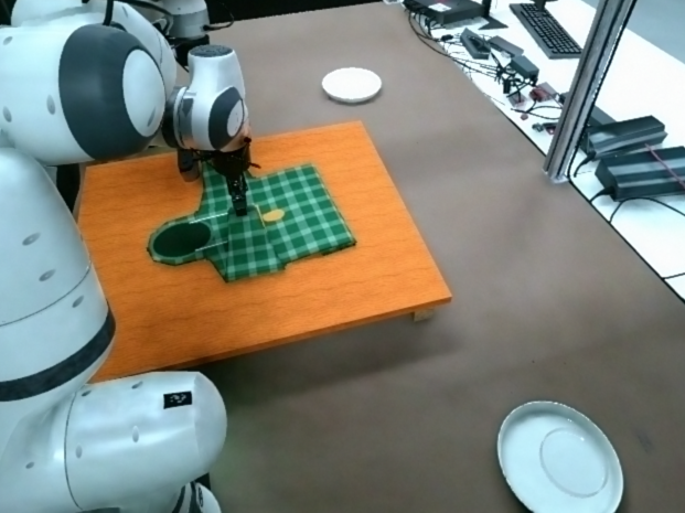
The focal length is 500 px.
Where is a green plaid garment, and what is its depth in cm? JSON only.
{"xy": [243, 243], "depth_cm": 101.1}
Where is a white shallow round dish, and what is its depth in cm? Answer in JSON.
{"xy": [568, 462], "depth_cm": 79.3}
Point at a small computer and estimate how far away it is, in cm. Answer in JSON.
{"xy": [440, 6], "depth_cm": 195.7}
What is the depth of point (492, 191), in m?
1.261
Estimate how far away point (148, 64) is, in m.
0.395
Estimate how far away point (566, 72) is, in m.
1.691
